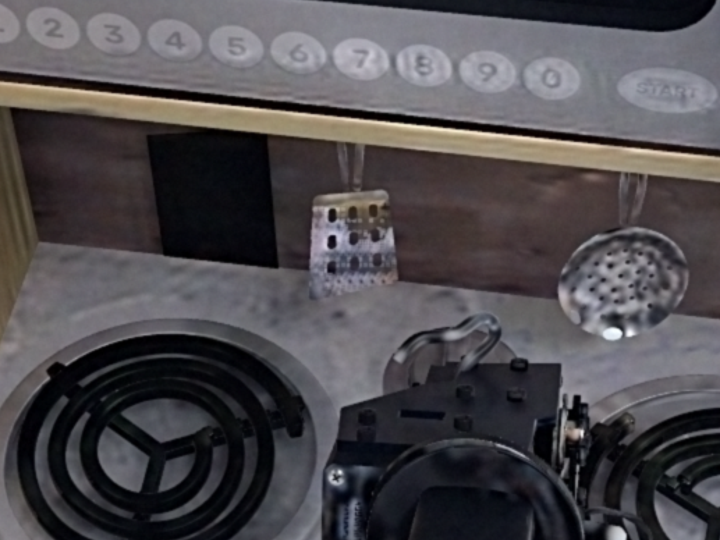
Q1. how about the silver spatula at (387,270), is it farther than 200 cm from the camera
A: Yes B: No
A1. B

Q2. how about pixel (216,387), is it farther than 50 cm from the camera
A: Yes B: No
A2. A

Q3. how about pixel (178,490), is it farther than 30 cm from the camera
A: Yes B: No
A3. A

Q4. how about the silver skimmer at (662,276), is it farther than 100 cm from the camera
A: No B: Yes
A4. A

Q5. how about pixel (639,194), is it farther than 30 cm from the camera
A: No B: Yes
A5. B

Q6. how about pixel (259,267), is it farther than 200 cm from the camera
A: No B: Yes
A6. A

